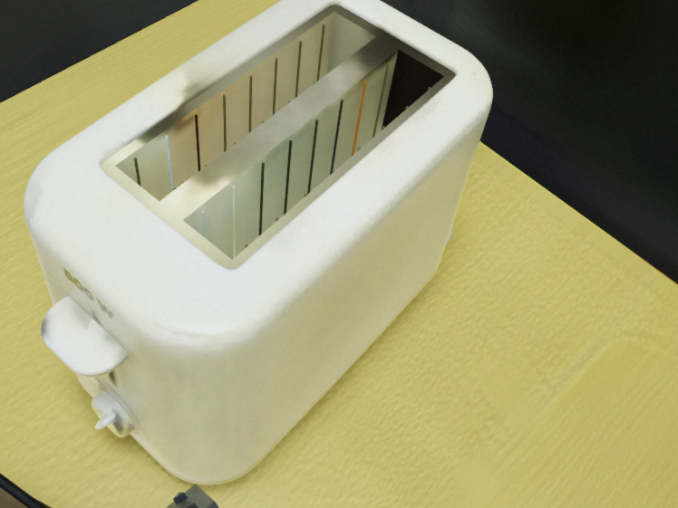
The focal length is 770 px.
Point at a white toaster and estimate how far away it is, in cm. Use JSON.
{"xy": [226, 262], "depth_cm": 30.6}
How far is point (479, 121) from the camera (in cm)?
36.9
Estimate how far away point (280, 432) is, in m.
0.403
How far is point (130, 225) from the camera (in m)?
0.311
